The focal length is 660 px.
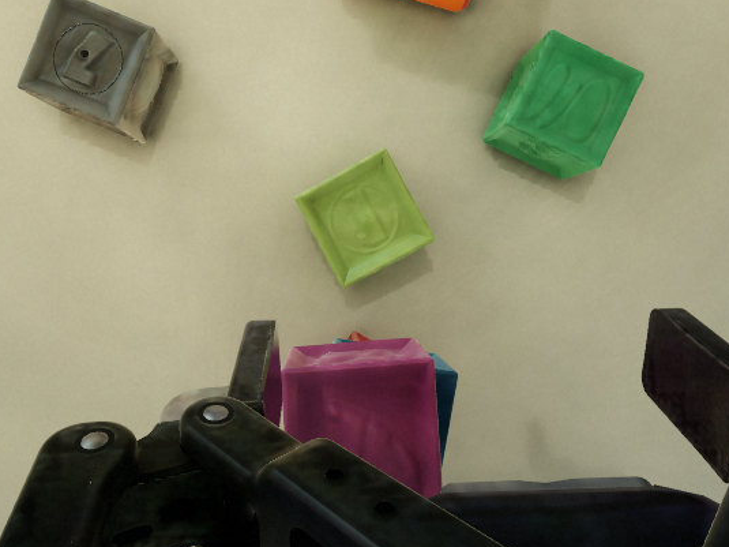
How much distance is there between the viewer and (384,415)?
0.236m

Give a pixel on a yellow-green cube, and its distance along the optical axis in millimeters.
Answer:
[375,202], 343 millimeters

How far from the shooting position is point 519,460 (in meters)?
0.404

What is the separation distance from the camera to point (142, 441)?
0.372 ft

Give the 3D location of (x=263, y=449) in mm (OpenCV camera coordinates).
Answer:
(-15, 26, 100)

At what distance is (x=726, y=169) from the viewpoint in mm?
405

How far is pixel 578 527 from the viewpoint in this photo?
0.290 feet

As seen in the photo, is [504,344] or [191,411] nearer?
[191,411]

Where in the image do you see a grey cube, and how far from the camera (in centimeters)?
(81, 72), 33.2 centimeters

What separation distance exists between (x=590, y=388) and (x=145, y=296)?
0.271 m

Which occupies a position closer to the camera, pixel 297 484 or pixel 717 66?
pixel 297 484

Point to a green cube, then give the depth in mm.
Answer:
[570,132], 346 mm

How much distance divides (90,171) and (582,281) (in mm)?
301

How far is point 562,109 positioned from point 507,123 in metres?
0.030

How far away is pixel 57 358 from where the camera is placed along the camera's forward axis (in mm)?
387

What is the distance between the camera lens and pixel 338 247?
34.2 cm

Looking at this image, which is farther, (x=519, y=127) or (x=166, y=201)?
(x=166, y=201)

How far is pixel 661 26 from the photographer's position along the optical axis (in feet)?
1.315

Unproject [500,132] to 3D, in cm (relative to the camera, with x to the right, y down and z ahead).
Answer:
(7.5, -7.8, 36.8)

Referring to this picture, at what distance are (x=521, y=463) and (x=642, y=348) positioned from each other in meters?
0.100
